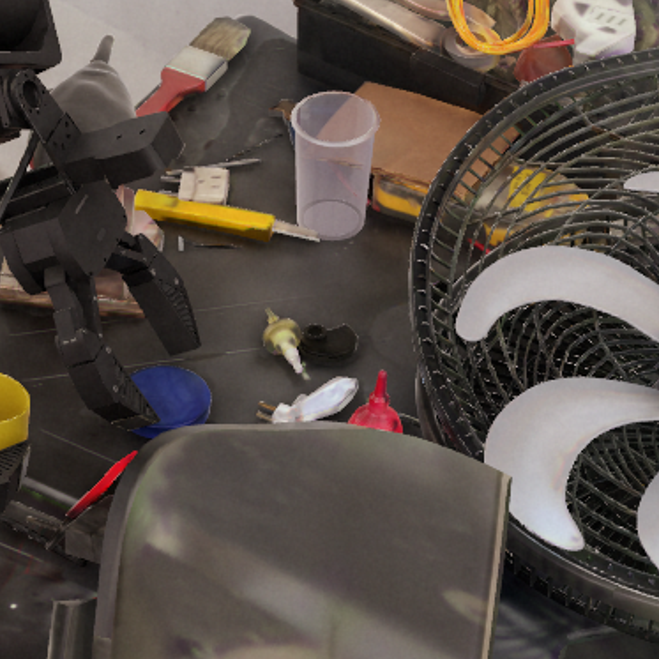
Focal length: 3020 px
> Along the viewing direction, how far away is the spot at column 13, row 322? Round it.
approximately 2.3 m
> Work out how far the clear plastic cup at column 333, row 196 is from the spot at column 596, row 294. Round it.
approximately 0.3 m
> Give the 3D distance separating the spot at column 13, row 322 and the spot at column 27, row 39. Round it.
approximately 0.2 m
> Find out if the spot at column 39, row 400 is farther than 5 m from the camera
no
> How far into the scene is the clear plastic cup at column 333, row 196, counting from the camera? Round it.
approximately 2.3 m
> how far away is the spot at column 214, row 343 from the spot at column 68, row 189
Round it.
approximately 0.2 m
